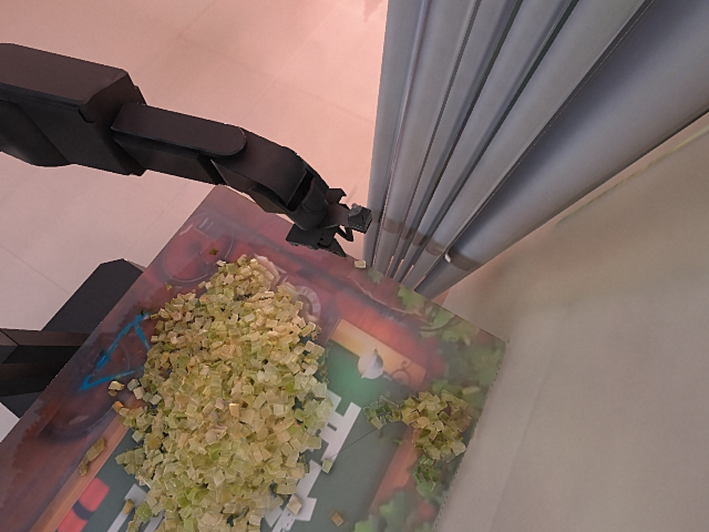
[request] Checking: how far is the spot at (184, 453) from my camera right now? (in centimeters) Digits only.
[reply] 42.7
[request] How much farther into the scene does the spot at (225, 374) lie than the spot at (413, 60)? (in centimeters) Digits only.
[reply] 10.4
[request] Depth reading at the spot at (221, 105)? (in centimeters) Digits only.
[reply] 164.7
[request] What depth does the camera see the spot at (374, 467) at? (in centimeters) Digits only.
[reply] 46.0
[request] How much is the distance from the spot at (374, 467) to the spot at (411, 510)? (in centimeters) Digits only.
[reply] 8.3
